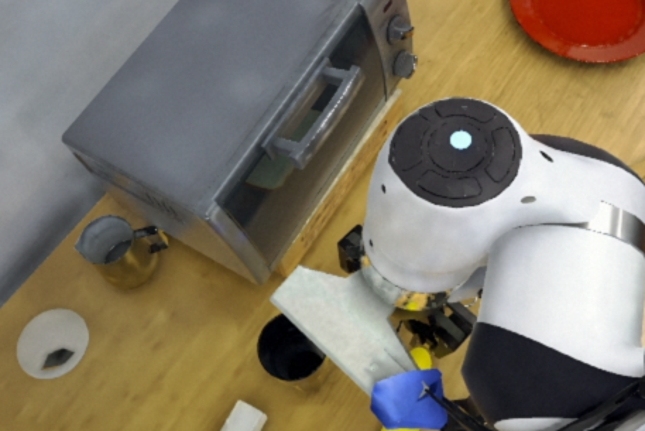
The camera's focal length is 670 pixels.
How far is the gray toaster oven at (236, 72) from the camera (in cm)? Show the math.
Physical size: about 27.4 cm
Edges: (161, 19), (351, 154)
Size in pixels = sqrt((351 - 161)^2 + (154 - 19)^2) = 233 px
Depth = focal length * physical size / size in pixels = 670 * 27.4 / 233 = 78.8 cm
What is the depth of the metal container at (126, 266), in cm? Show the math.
Physical size: about 10.7 cm
Edges: (83, 229), (156, 268)
Size in pixels = sqrt((156 - 83)^2 + (268 - 229)^2) = 83 px
Depth = focal length * physical size / size in pixels = 670 * 10.7 / 83 = 86.4 cm
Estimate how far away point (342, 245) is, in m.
0.59
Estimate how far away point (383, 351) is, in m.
0.48
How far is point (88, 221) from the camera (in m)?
0.94
